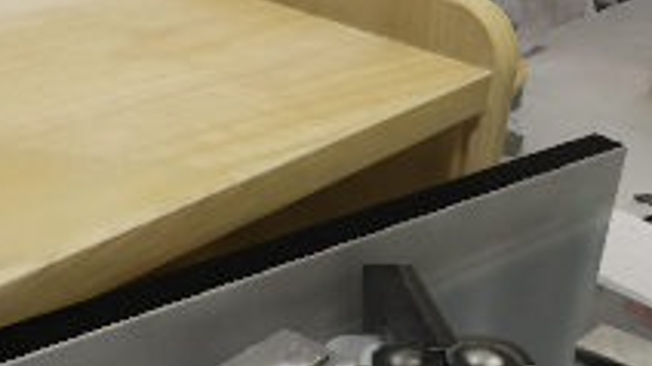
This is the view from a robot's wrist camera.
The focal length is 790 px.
Q1. Is the spot at pixel (176, 278) farther from the camera than the spot at pixel (441, 118)?
[1] No [2] Yes
A1. [1] No

Q2. Is the spot at pixel (143, 324) farther from the camera than the spot at pixel (422, 161)?
[1] No [2] Yes
A2. [1] No

Q3. Is the spot at pixel (1, 324) farther from the camera than the spot at pixel (296, 299)?
[1] Yes [2] No
A3. [2] No

